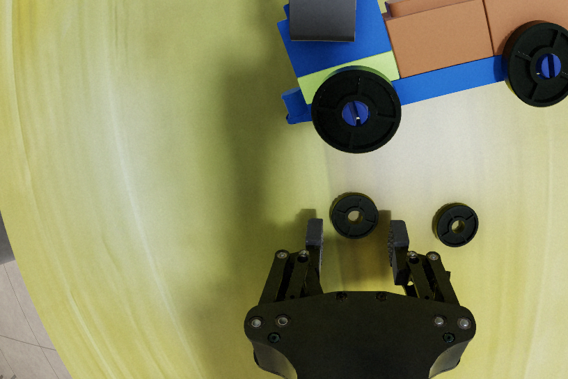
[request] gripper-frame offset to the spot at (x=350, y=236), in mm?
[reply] Left: 3 mm, down: 9 mm and forward: 9 mm
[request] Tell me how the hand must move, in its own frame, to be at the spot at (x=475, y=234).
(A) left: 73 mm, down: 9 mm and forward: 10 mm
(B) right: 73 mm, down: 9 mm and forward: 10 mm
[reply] (B) right: 73 mm, down: 9 mm and forward: 10 mm
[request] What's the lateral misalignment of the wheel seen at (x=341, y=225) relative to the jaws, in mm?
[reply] Left: 8 mm
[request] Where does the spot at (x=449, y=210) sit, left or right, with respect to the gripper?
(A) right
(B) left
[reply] (A) right
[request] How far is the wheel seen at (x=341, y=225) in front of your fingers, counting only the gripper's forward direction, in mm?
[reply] 14 mm
